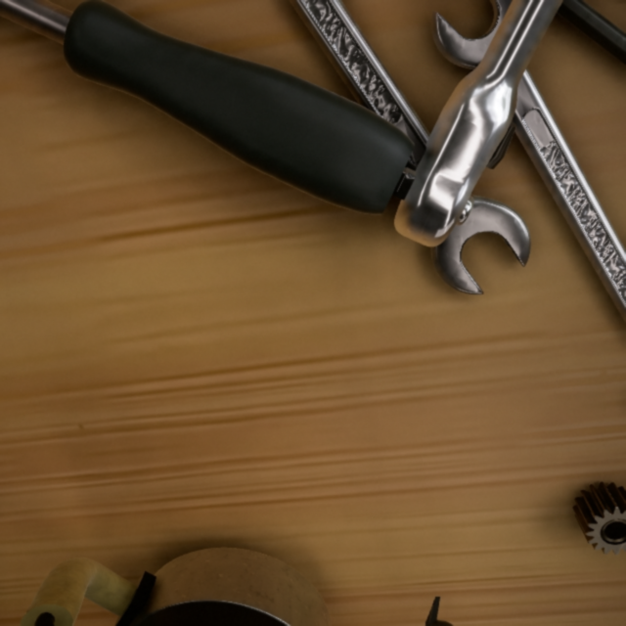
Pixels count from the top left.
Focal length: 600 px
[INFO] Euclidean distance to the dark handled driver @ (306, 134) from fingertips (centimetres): 10.4
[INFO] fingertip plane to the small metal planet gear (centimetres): 8.5
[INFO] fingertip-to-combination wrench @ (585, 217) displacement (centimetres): right: 7.3, up: 4.3, forward: 9.4
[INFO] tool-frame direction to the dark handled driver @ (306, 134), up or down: up
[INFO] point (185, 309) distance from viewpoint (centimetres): 18.6
